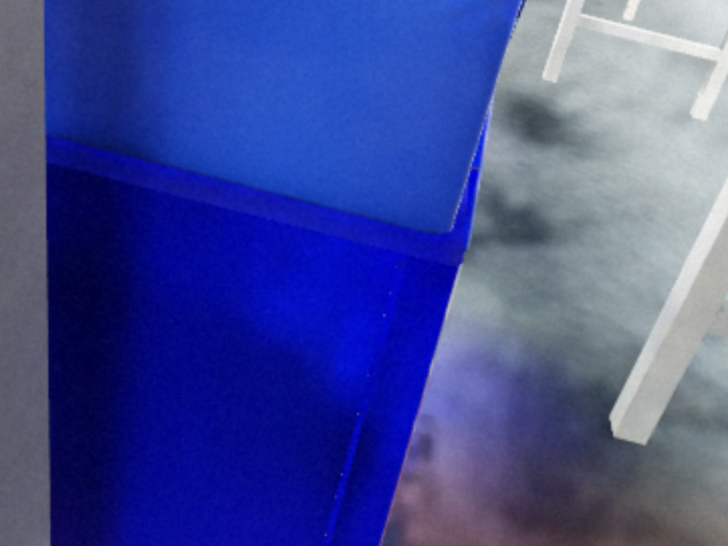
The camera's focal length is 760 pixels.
<question>How far into the scene is the spot at pixel 559,281, counting from the camera (centimeters)?</question>
<answer>About 121.0 centimetres</answer>
<question>How far into the scene is the spot at pixel 337,389, counting from the camera (centimeters)?</question>
<answer>About 27.5 centimetres</answer>
<question>How far into the scene is the spot at pixel 307,228, counting from the camera (centimeters)?</question>
<answer>About 24.5 centimetres</answer>
<question>How far into the scene is the spot at pixel 497,218, counting from the camera (centimeters)?</question>
<answer>About 135.8 centimetres</answer>
<question>How far into the scene is the spot at pixel 5,353, counting from the camera (centimeters)?</question>
<answer>About 16.8 centimetres</answer>
<question>How far into the scene is the spot at pixel 339,123, counting from the camera (centimeters)?</question>
<answer>About 24.1 centimetres</answer>
<question>Say how far the spot at pixel 406,25 is from the spot at pixel 339,123. Use centimeters.</question>
<answer>About 3.8 centimetres</answer>
<question>Say the depth of the spot at pixel 406,25. Use centimeters.</question>
<answer>About 22.3 centimetres</answer>
